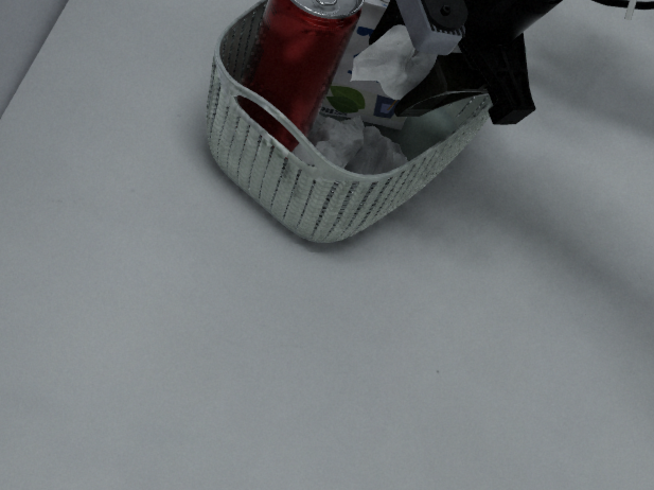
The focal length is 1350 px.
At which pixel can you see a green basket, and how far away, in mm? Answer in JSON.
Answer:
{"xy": [347, 215], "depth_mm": 858}

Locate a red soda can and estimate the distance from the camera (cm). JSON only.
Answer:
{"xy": [310, 47], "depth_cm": 83.1}

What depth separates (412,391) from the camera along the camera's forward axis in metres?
0.85

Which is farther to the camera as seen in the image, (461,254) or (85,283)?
(461,254)

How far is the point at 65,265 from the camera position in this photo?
83.4cm

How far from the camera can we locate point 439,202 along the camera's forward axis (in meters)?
0.96

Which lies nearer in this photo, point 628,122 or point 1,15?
point 1,15

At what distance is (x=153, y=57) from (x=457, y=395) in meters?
0.32

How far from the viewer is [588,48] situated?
1.11m

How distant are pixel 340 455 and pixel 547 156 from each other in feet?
1.06

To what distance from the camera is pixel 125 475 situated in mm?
763

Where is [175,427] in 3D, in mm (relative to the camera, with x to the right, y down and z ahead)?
(-88, 107, 790)

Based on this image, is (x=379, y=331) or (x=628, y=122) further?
(x=628, y=122)

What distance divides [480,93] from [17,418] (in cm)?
33.7

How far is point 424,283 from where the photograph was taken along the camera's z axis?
909mm

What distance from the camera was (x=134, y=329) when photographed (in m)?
0.82

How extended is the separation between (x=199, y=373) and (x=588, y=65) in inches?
18.08

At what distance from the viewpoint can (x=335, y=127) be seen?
929mm

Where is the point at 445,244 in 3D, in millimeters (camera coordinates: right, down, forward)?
(82, 0, 935)
